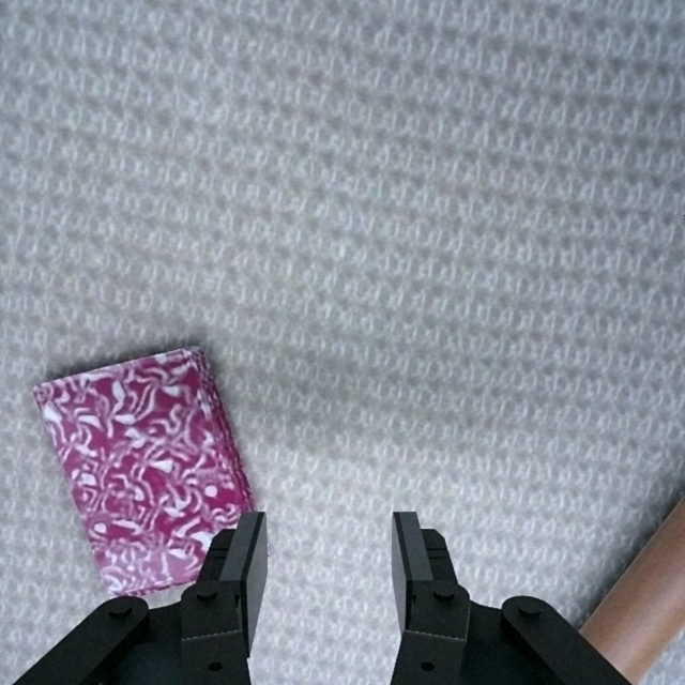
> Compute the depth of the spot at <237, 550> in camera coordinates.
Roughly 0.178 metres
> Compute the depth of the playing card at <214, 389> in camera coordinates.
Roughly 0.244 metres
> Compute the depth of the spot at <230, 657> in camera coordinates.
Roughly 0.131 metres
> Compute the depth of the spot at <177, 422> in camera coordinates.
Roughly 0.243 metres
> Compute the depth of the spot at <476, 613> in camera coordinates.
Roughly 0.160 metres
> Compute the depth of the spot at <197, 527> in camera coordinates.
Roughly 0.254 metres
